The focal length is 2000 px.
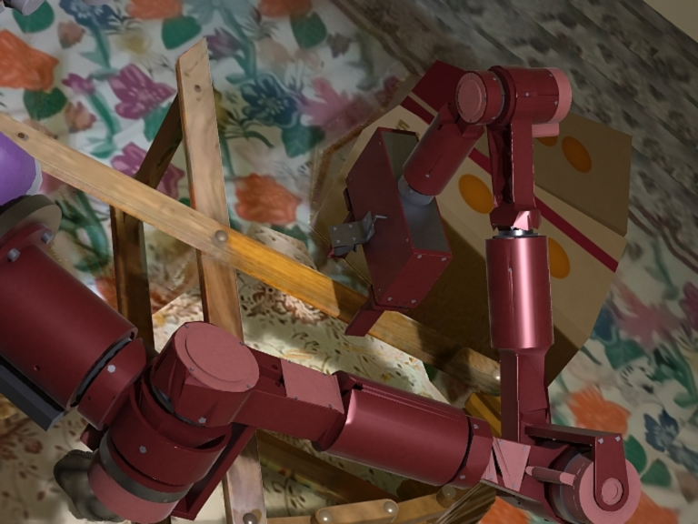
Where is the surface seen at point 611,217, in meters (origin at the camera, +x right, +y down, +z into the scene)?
(0.378, -0.063, 2.885)

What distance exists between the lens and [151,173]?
2311 millimetres

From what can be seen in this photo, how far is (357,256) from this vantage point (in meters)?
2.908

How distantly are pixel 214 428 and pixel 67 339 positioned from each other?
5.69 inches

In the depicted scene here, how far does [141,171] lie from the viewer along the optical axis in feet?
7.705

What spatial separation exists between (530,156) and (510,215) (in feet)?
0.192

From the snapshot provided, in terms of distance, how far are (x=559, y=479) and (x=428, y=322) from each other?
1.111 metres

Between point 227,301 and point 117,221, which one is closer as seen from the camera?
point 227,301

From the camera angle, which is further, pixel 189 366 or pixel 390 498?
pixel 390 498

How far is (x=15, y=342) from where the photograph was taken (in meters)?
1.703

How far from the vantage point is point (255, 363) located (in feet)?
5.575

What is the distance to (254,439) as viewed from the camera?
195.1 centimetres

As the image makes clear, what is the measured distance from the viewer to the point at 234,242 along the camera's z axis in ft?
6.819

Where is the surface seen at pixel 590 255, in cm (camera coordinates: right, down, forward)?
(34.0, -1.0, 281.9)

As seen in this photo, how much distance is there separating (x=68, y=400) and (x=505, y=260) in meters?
0.435

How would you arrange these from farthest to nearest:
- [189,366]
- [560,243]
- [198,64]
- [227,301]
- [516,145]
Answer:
[560,243] → [198,64] → [227,301] → [516,145] → [189,366]

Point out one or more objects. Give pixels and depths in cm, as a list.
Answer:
- brown wooden folding stand (184, 122): 218.7 cm

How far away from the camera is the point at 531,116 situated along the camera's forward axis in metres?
1.879
